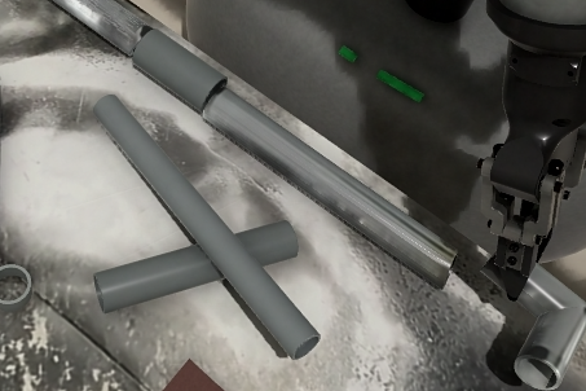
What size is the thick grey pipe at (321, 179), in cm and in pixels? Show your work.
Real span ≈ 20.4 cm
Edge pixels: (209, 100), (451, 270)
Span in pixels = sqrt((451 - 209)^2 + (270 - 100)^2) = 296 px
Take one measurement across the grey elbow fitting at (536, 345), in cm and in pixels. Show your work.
Real span ≈ 6.3 cm
Edge pixels: (520, 379), (565, 286)
Span in pixels = sqrt((565 - 520)^2 + (379 - 286)^2) = 103 px
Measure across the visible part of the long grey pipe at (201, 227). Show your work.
Real span ≈ 2.0 cm
Edge pixels: (192, 235), (217, 214)
Span in pixels = sqrt((217 - 192)^2 + (235 - 214)^2) = 33 px
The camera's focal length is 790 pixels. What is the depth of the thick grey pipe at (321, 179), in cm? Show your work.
Depth = focal length * real span / span in pixels = 790 * 20.4 / 296 = 54.4 cm
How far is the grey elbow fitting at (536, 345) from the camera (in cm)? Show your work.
Depth = focal length * real span / span in pixels = 790 * 6.3 / 103 = 48.3 cm
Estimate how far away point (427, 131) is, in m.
0.668
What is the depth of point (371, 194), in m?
0.547
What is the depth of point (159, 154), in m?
0.538
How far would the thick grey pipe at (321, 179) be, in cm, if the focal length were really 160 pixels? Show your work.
Depth = focal length * real span / span in pixels = 160 * 20.4 / 296 = 11.0 cm
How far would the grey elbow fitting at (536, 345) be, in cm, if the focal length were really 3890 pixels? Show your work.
Depth = focal length * real span / span in pixels = 3890 * 6.3 / 103 = 237.9 cm
